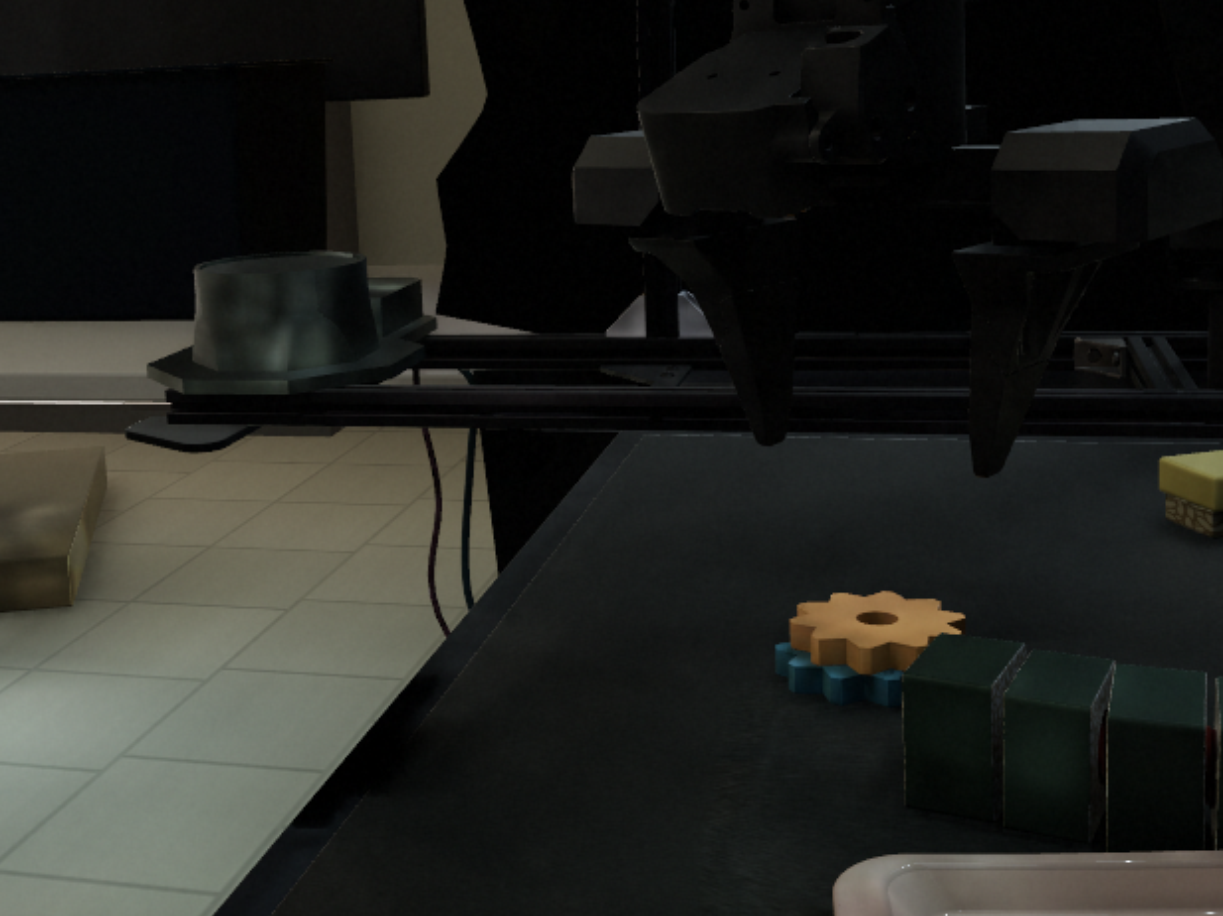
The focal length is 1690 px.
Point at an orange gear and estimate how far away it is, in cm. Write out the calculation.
Location: (835, 641)
Edges: (791, 636), (965, 629)
Size in the image = √((965 − 791)² + (636 − 629)²) = 174 px
Real size ≈ 5.3 cm
Depth = focal length × real size / size in the image = 1690 × 5.3 / 174 = 51.5 cm
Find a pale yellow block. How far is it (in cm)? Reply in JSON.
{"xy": [1206, 480], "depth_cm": 63.9}
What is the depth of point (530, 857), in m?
0.420
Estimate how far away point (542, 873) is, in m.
0.411
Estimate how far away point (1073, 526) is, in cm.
67.1
